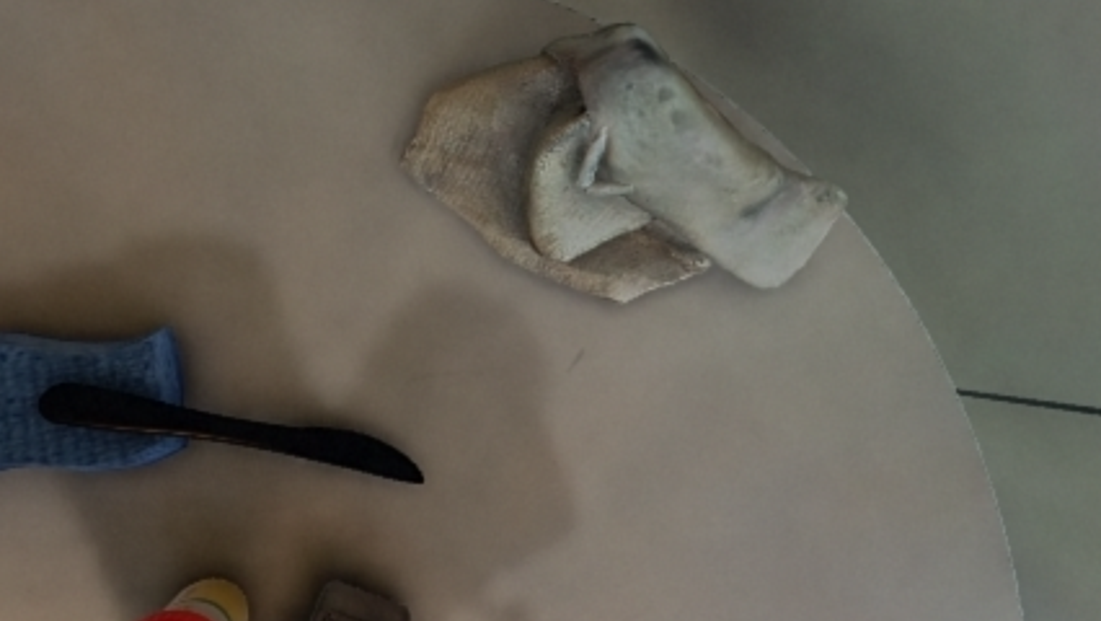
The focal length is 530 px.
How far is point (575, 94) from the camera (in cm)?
30.4
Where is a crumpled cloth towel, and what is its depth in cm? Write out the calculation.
Pixel: (513, 156)
Edge pixels: (481, 70), (747, 284)
Size in pixels = sqrt((747 - 481)^2 + (284 - 70)^2) = 341 px
Physical size ≈ 21.1 cm
Distance = focal length * physical size / size in pixels = 530 * 21.1 / 341 = 32.8 cm
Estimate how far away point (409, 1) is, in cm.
34.6
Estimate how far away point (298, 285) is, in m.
0.309
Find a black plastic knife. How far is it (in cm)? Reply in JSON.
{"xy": [161, 415], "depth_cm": 26.4}
